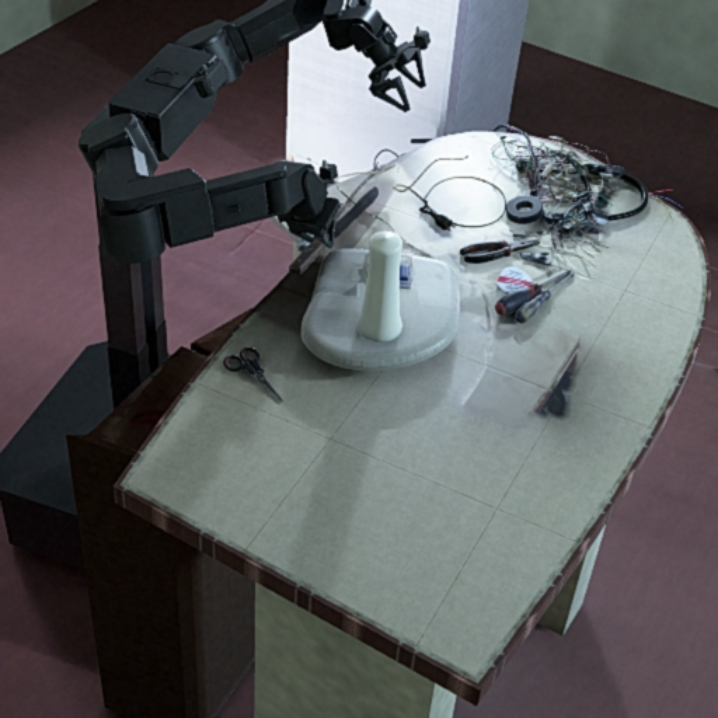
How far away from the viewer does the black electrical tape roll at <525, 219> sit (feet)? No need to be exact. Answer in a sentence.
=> Its depth is about 8 ft.
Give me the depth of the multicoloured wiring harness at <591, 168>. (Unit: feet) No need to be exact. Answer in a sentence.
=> That's 9 ft.
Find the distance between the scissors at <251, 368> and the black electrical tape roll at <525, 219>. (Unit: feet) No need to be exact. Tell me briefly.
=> Looks like 2 ft.
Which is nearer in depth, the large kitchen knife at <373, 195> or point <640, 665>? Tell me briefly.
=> Closer: the large kitchen knife at <373, 195>
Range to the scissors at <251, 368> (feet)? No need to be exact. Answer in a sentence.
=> I'd estimate 7 ft.
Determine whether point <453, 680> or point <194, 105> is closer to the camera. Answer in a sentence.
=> Point <453, 680> is closest.
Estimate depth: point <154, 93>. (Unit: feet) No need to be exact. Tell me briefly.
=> Looks like 8 ft.
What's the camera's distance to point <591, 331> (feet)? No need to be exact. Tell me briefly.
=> Looks like 8 ft.
